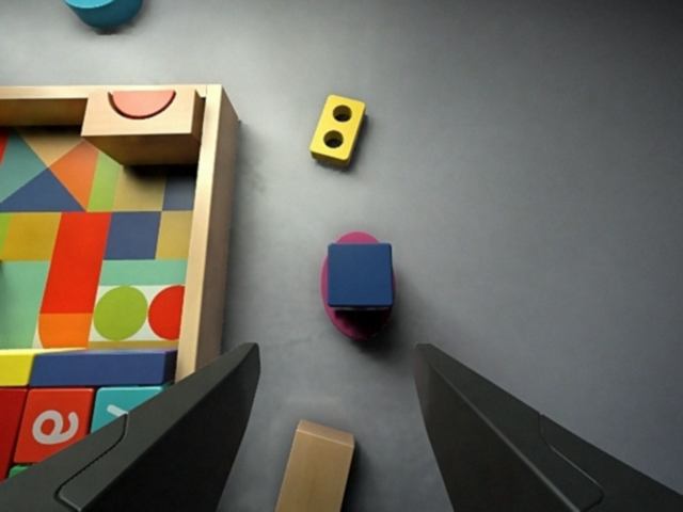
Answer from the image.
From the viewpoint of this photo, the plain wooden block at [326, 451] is 5.5 inches away.
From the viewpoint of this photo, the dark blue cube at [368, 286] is 5.0 inches away.
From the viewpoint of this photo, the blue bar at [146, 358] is 5.1 inches away.
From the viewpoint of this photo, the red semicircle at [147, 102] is 6.3 inches away.
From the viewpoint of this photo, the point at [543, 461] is 1.5 inches away.
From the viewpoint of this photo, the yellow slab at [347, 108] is 7.6 inches away.
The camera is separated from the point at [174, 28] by 8.5 inches.
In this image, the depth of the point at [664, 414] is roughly 6.2 inches.
